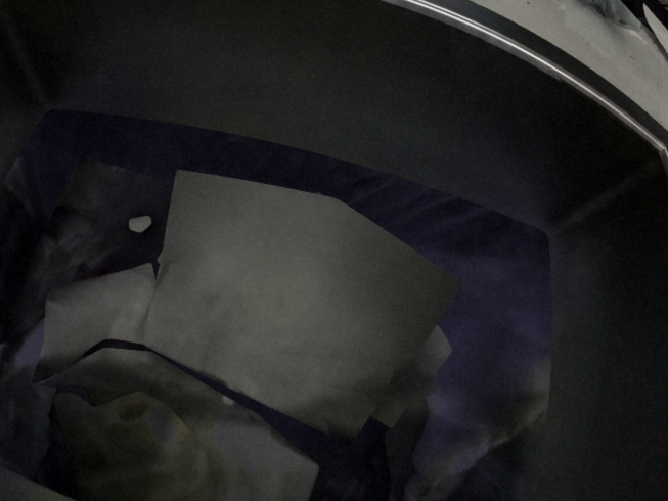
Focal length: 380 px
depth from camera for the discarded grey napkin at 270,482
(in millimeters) 186
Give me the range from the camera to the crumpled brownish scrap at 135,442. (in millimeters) 187
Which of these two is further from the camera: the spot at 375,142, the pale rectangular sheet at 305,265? pale rectangular sheet at 305,265
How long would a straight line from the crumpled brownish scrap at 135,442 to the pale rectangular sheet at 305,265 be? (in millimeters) 155
